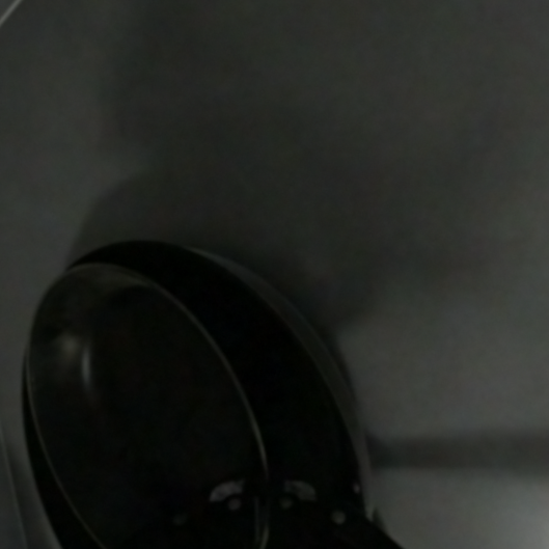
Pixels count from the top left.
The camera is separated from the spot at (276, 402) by 0.195 m.
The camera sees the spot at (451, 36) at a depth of 0.139 m.
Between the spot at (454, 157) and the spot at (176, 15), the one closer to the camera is the spot at (454, 157).
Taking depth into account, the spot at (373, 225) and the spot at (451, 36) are 0.091 m apart.
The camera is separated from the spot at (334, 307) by 0.178 m.
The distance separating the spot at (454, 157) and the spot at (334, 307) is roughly 0.095 m.
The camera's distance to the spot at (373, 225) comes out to 0.163 m.
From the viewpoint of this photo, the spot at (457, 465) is 0.156 m away.
